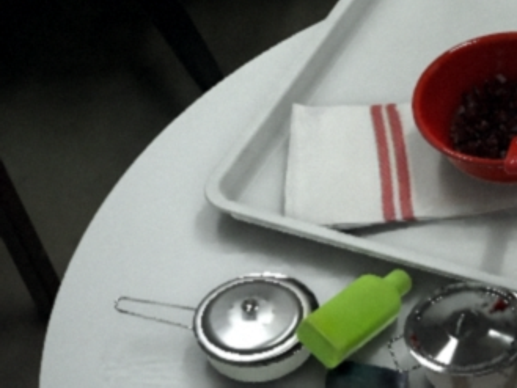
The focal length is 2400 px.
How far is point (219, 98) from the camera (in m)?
2.14
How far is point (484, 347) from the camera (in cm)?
183.1
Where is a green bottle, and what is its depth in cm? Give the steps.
Position in the image: (348, 319)
Edge pixels: (334, 297), (368, 340)
Size in pixels = √((368 − 334)² + (340 − 297)²) = 55 px
Physical size ≈ 4.3 cm
Depth = focal length × physical size ÷ size in pixels = 2400 × 4.3 ÷ 55 = 187.6 cm
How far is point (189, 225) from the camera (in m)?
2.03
